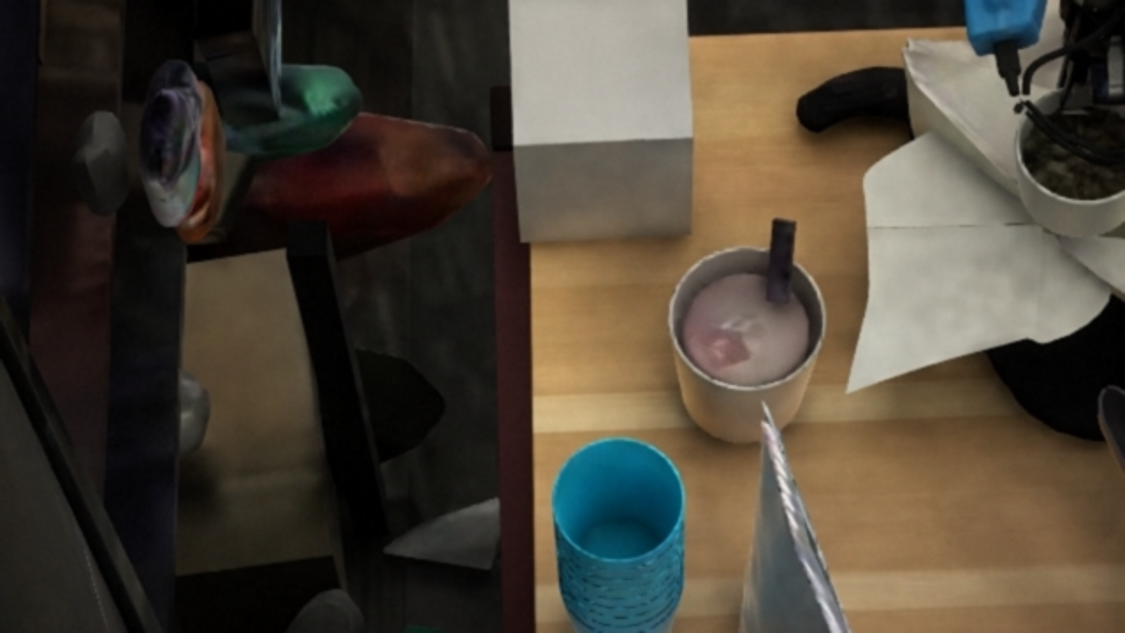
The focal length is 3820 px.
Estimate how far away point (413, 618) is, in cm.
354.9
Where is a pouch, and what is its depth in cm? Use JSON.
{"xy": [805, 603], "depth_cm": 223.5}
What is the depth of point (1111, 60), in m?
2.230
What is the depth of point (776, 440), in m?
2.243
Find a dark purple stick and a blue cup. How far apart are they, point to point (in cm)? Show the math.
Dark purple stick: at (781, 280), depth ≈ 243.0 cm
Blue cup: at (628, 524), depth ≈ 234.8 cm
Offset across the image ≈ 18.0 cm
Depth offset = 243.0 - 234.8 = 8.2 cm
Distance = √(offset across the image² + depth offset²) = √(18.0² + 8.2²) = 19.8 cm
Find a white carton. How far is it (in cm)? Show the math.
Position in the image: (607, 97)
Opposite edges: (511, 121), (692, 113)
Size in the image = √((692 - 511)² + (121 - 113)²) = 181 px
Physical size ≈ 11.6 cm
Depth = focal length · physical size / size in the image = 3820 · 11.6 / 181 = 244.8 cm
